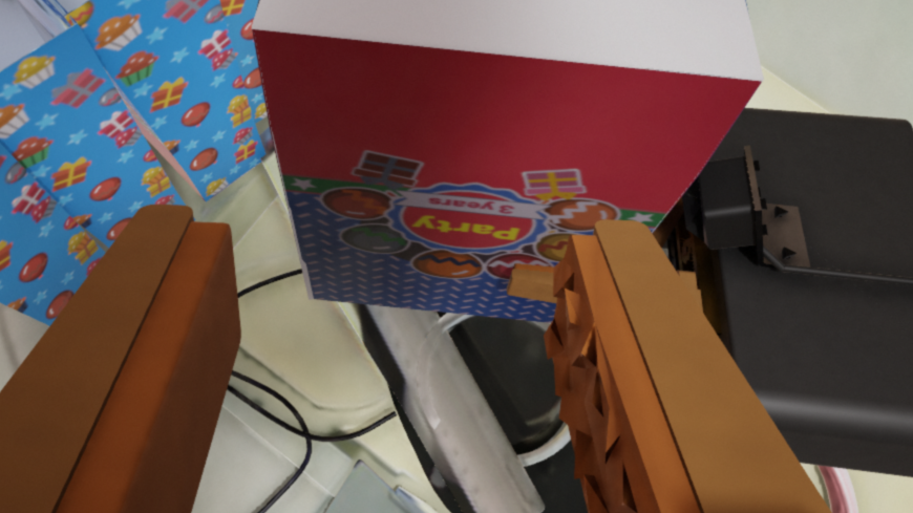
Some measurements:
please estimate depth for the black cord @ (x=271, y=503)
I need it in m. 0.399
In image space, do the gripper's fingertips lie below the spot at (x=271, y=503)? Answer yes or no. no
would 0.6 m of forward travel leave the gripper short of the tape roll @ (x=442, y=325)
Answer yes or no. no
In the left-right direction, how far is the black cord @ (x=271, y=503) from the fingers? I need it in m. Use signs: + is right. -0.070
